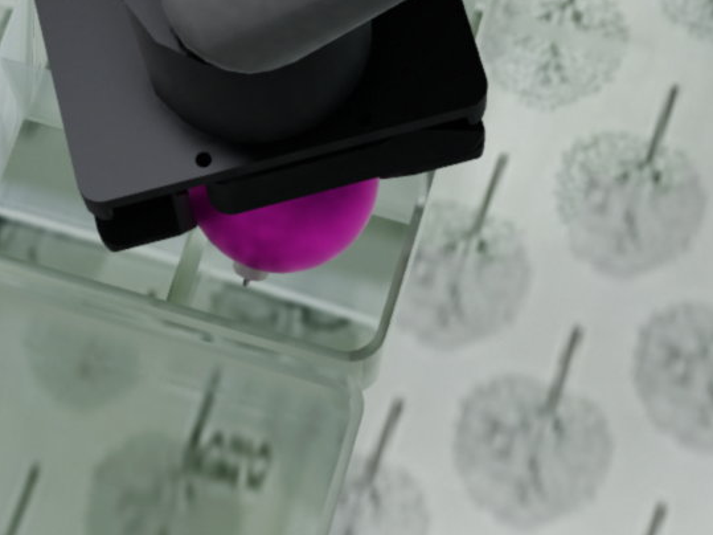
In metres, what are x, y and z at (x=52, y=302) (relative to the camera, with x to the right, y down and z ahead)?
(-0.095, 0.011, 0.648)

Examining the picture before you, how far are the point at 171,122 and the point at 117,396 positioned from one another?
6.51 inches

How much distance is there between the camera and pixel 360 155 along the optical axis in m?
0.52

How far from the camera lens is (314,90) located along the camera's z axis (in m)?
0.48

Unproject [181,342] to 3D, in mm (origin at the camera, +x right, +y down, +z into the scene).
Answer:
(-54, 23, 647)

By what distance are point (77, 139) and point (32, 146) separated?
0.669 ft

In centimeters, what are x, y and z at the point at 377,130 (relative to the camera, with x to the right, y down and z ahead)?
(0.5, -3.3, 50.2)

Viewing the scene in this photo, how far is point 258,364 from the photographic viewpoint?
2.116 ft

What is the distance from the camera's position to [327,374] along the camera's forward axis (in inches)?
24.90

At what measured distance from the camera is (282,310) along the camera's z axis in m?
0.69

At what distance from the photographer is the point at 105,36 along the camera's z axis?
513 millimetres

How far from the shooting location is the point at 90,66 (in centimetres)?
51.0

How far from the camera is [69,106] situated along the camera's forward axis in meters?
0.51

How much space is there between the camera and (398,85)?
506mm

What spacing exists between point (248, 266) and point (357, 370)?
0.216 feet
